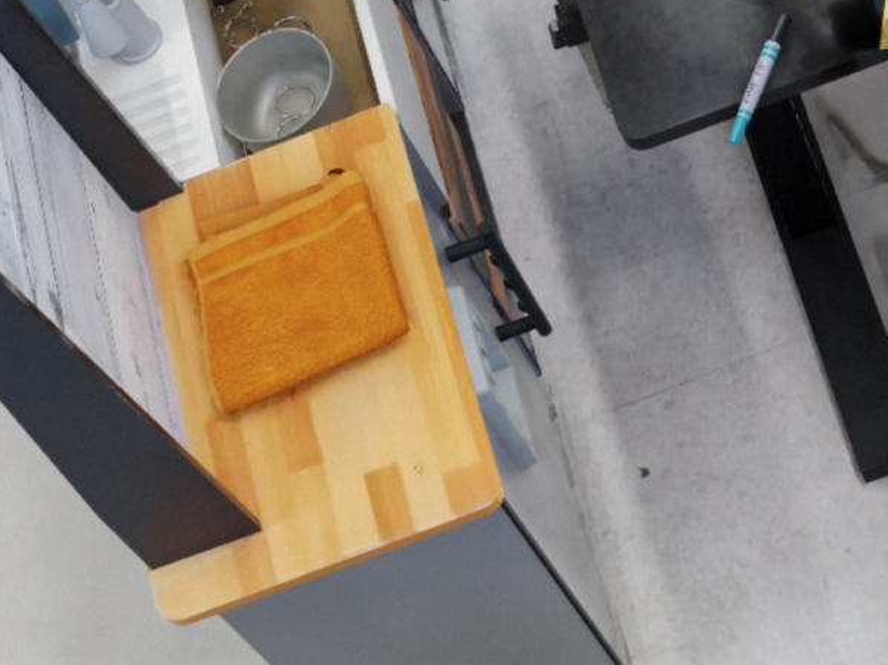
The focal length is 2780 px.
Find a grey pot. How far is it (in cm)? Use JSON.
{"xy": [259, 64], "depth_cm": 254.7}
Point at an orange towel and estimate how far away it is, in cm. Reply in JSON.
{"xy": [268, 319], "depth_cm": 229.5}
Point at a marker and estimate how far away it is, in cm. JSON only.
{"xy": [745, 111], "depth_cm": 208.1}
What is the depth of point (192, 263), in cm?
235.1
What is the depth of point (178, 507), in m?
2.17
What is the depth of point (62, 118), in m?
2.30
